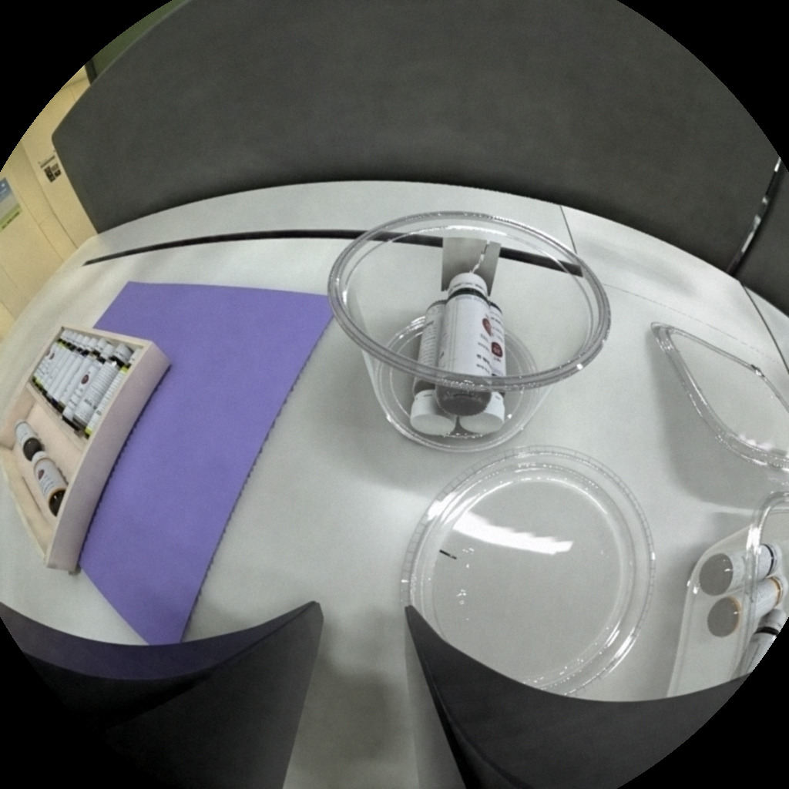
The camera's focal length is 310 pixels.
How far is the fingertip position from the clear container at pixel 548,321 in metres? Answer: It measures 0.161 m.
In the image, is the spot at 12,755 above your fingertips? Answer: No.
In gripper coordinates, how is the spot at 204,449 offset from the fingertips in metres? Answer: It's 0.100 m left, 0.019 m up and 0.078 m forward.
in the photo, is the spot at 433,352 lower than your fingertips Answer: No.
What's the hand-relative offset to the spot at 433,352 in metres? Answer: That's 0.030 m right, 0.071 m up and 0.091 m forward.
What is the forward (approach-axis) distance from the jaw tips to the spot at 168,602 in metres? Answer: 0.008 m from the fingertips.
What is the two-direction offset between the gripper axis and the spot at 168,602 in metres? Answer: Just 0.108 m left and 0.040 m down.
